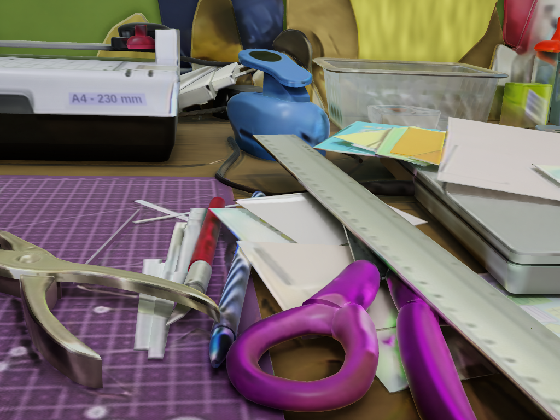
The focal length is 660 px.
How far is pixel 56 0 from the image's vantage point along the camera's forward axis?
2.105 feet

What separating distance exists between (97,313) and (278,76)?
29.5 centimetres

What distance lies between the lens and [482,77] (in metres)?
0.583

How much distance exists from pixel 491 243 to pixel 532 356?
0.313 feet

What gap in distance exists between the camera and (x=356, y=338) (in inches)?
7.96

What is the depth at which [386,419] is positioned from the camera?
188 millimetres

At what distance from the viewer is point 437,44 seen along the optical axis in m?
0.688

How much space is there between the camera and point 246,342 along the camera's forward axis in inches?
7.87

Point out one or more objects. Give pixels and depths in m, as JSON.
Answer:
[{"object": "purple handled scissors", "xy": [357, 340], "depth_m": 0.201}, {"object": "metal ruler", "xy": [537, 370], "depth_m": 0.186}]

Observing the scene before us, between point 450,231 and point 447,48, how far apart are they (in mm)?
407

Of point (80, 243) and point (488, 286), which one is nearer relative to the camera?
point (488, 286)

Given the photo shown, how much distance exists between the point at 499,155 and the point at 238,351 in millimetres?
271

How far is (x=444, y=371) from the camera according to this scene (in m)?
0.188

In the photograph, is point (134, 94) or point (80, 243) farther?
point (134, 94)

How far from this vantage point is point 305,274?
263mm

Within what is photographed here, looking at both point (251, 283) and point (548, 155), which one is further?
point (548, 155)

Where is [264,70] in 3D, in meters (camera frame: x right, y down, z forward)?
(-0.011, -0.106, 0.502)

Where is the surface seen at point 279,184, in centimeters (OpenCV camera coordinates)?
(-0.1, -1.7, 42.9)
